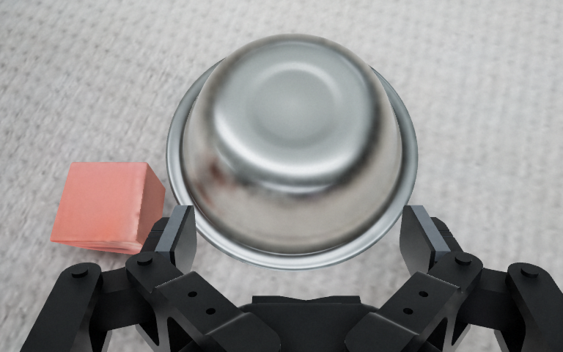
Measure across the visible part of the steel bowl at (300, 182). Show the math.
Actual size ≈ 11.4 cm
Edges: (223, 58), (361, 253)
Apparent size = √((361 − 223)² + (253 − 58)²) = 239 px
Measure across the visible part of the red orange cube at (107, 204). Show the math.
Actual size ≈ 4.6 cm
Edges: (60, 198), (162, 211)
Apparent size = √((162 − 60)² + (211 − 198)²) = 103 px
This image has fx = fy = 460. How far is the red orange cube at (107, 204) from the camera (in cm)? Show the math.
Distance from the camera = focal length × actual size / apparent size = 460 × 4.6 / 103 = 20.5 cm
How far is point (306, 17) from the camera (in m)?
0.278
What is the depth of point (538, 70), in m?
0.264
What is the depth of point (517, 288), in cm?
13.4
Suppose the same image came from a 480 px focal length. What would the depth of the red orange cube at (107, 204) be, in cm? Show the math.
Distance from the camera = focal length × actual size / apparent size = 480 × 4.6 / 103 = 21.4 cm
